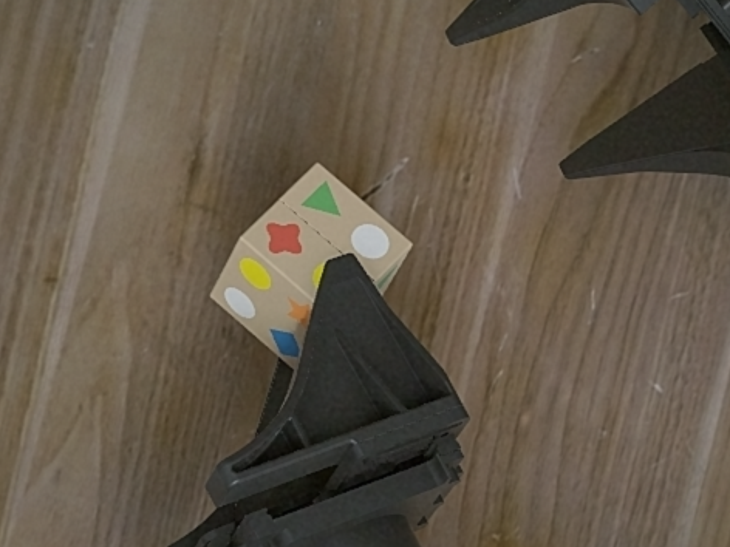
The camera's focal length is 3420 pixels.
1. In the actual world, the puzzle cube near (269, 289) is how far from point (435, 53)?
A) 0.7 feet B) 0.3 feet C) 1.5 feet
A
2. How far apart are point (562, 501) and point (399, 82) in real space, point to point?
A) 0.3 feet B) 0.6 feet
B
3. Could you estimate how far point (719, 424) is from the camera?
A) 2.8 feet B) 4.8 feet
B
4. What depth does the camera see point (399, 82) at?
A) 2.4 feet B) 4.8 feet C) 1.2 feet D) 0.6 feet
B
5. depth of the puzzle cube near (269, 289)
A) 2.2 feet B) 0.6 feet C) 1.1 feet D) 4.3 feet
D
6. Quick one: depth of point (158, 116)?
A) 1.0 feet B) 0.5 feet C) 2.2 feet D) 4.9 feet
D
